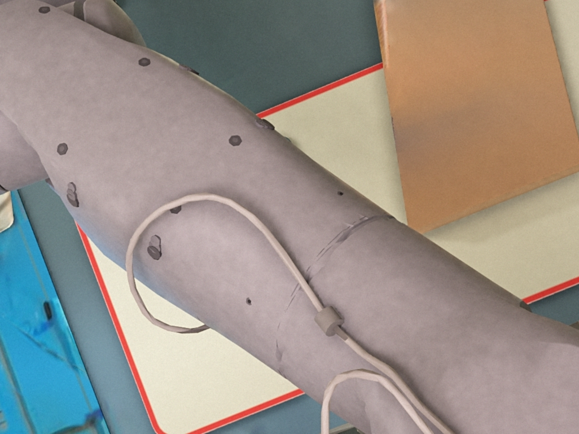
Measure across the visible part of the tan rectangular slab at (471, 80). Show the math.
Physical span ≈ 12.6 cm
Edges: (388, 102), (558, 59)
Span in the image = √((558 - 388)² + (102 - 59)²) = 175 px
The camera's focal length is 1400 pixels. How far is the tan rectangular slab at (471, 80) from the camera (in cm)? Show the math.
Depth = focal length × physical span / span in the image = 1400 × 12.6 / 175 = 100.8 cm
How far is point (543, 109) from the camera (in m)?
1.002
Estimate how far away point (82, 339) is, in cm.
104.6
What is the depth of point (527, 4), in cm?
101.9
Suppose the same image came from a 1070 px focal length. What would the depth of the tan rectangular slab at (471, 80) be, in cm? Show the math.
Depth = focal length × physical span / span in the image = 1070 × 12.6 / 175 = 77.0 cm
